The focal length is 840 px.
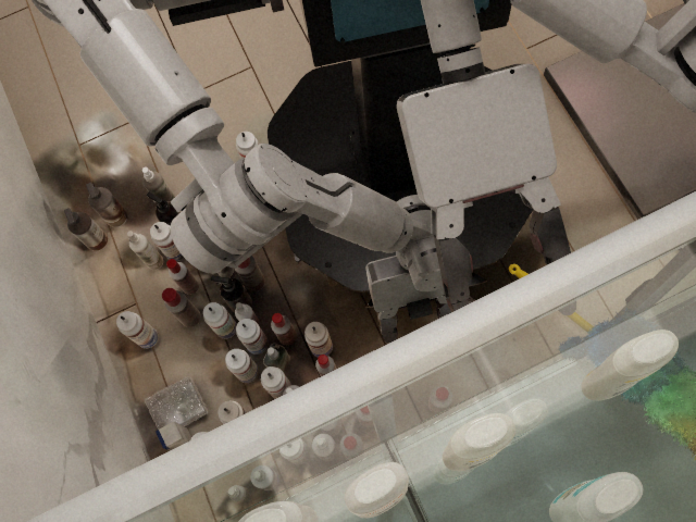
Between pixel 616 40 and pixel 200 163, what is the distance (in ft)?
1.51

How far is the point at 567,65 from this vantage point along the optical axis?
6.689 ft

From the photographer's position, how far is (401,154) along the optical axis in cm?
154.8

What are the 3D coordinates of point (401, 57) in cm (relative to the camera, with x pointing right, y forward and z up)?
(7.9, 123.3, 30.1)

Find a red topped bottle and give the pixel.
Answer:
(184, 313)

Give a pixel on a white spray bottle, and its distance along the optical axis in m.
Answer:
(150, 253), 1.887 m

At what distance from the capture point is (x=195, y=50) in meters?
2.16

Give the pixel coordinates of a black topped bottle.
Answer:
(78, 227)

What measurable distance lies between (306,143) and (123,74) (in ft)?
2.79

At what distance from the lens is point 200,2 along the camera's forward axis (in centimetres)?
108.5

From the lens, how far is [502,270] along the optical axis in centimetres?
192.4

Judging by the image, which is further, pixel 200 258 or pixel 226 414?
pixel 226 414

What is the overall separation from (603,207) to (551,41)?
45.7cm

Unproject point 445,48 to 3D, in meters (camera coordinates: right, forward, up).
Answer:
(0.103, 0.884, 0.225)

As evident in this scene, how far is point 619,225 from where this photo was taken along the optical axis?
1.94 metres

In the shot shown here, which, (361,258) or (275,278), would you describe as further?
(275,278)

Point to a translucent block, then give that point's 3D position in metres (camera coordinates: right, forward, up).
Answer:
(186,396), at (-0.356, 1.841, -0.298)

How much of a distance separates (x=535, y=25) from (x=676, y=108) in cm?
40.8

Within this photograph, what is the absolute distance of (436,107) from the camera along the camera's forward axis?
897 millimetres

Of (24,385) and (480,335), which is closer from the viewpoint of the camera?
(480,335)

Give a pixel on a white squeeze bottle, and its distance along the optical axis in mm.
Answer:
[257, 348], 1844 mm

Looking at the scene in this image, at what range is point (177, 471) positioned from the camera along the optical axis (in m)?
0.79
